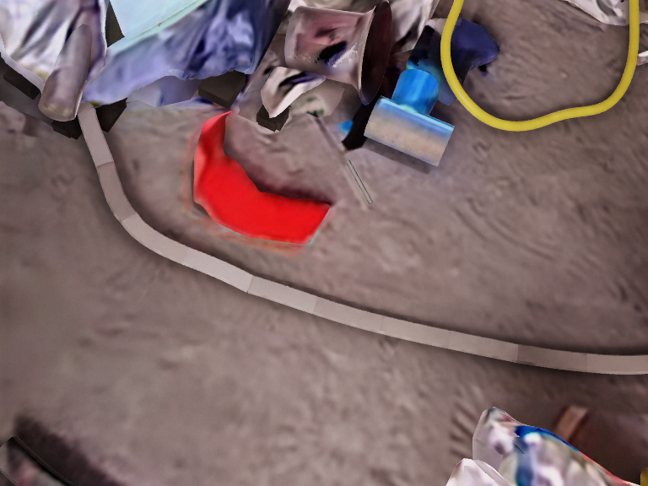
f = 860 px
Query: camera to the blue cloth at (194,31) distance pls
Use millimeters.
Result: 613
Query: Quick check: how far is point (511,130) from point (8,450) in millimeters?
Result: 412
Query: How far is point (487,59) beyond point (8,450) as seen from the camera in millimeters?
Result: 151
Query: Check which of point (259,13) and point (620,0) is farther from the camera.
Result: point (620,0)
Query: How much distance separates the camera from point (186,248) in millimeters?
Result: 582
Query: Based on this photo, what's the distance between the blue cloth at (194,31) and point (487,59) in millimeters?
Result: 224
